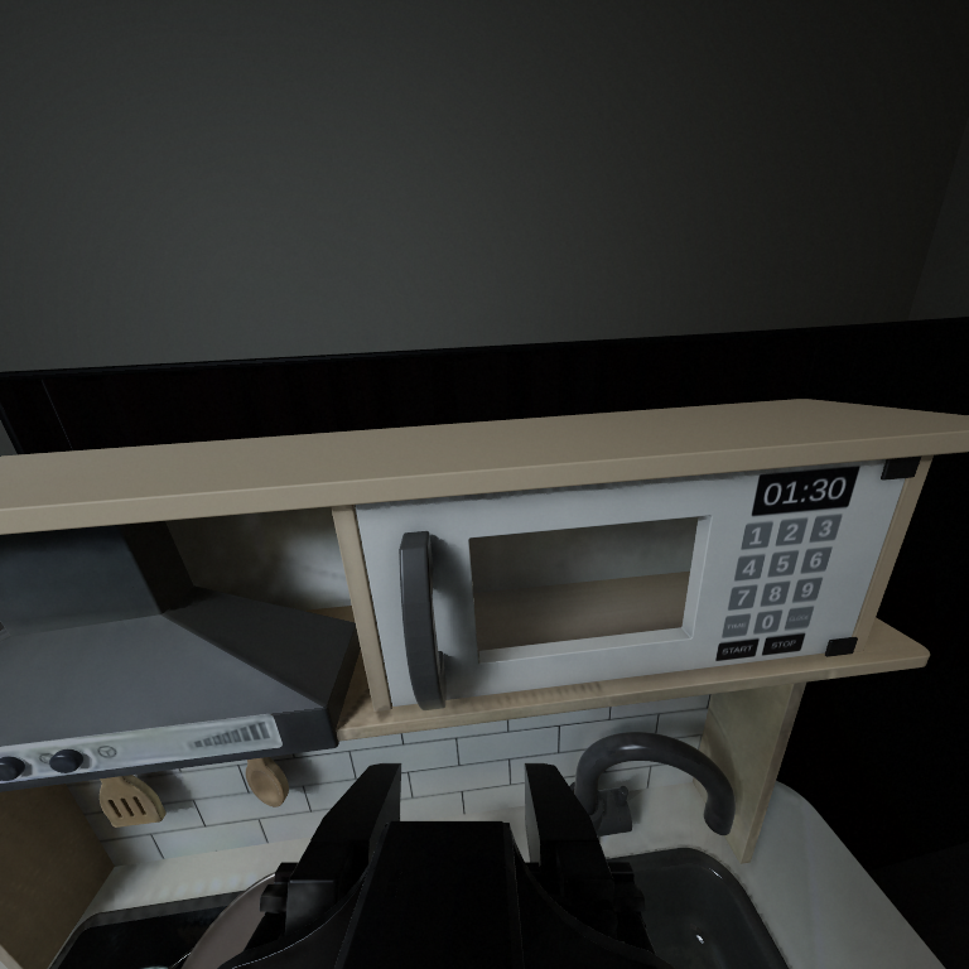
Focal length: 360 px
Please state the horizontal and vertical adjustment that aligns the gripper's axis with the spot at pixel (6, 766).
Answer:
In gripper coordinates, pointing the fingers straight at the spot at pixel (6, 766) calls for a shift of 0.22 metres left and 0.01 metres down.
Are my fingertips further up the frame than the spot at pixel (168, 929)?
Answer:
Yes.
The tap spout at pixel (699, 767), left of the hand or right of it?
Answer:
Right, no doubt.
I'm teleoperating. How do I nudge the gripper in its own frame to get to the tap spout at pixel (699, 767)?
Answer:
The fingertips will meet the tap spout at pixel (699, 767) after a gripper-frame move of 0.18 metres right, 0.09 metres down and 0.16 metres forward.
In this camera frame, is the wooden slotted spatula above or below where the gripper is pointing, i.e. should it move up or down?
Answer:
Shift down, then it points at the wooden slotted spatula.
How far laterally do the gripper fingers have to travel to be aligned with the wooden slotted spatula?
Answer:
My estimate is 0.28 metres left.
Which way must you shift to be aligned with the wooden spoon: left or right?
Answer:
Hmm, left.
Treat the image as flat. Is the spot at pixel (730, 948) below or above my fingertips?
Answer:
In the image, the spot at pixel (730, 948) is below the fingertips.
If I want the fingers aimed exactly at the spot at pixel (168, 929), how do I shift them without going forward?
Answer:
Approximately 0.26 metres left and 0.24 metres down.
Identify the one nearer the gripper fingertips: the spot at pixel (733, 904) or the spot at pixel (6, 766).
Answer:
The answer is the spot at pixel (6, 766).
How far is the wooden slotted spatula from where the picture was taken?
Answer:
About 0.30 metres.
